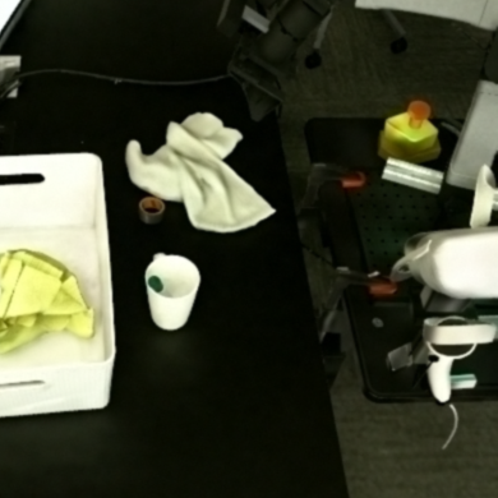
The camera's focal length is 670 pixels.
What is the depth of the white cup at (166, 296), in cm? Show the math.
Physical span: about 11.6 cm
Opposite edges: (158, 325), (178, 256)
Apparent span = sqrt((178 - 158)^2 + (325 - 256)^2) = 72 px
Depth = focal length * physical span / apparent span = 670 * 11.6 / 72 = 107.9 cm
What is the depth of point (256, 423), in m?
0.992
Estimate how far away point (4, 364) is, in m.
1.027
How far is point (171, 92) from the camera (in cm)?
142.2
